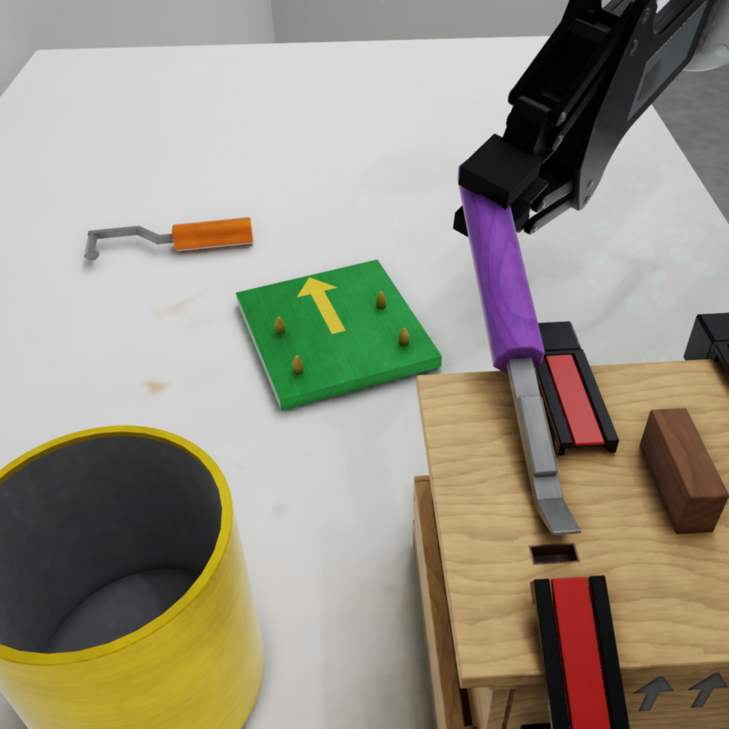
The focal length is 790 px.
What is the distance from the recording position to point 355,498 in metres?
0.316

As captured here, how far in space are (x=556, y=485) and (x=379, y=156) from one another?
367 millimetres

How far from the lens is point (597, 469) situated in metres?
0.212

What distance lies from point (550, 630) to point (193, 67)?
0.590 metres

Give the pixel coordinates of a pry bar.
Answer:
(520,337)

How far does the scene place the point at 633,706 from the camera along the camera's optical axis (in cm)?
19.2

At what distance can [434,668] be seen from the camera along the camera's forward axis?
23.6 centimetres

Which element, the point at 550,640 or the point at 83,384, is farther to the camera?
the point at 83,384

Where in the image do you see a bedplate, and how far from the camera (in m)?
(360, 304), 0.395 m

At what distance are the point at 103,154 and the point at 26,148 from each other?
57mm

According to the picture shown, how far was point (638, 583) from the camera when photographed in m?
0.186

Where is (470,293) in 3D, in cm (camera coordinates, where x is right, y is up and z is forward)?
(5.5, 3.7, 41.3)

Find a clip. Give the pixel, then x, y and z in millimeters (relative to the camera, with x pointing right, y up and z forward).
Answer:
(589, 686), at (48, -68, 168)

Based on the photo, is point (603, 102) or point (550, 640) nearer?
point (550, 640)

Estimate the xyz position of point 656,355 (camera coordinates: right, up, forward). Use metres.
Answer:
(0.138, 0.004, 0.374)

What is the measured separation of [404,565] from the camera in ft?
0.960

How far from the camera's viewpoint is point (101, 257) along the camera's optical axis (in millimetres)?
447

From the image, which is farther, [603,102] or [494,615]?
[603,102]

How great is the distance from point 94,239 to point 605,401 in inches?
12.57

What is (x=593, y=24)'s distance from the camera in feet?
0.892
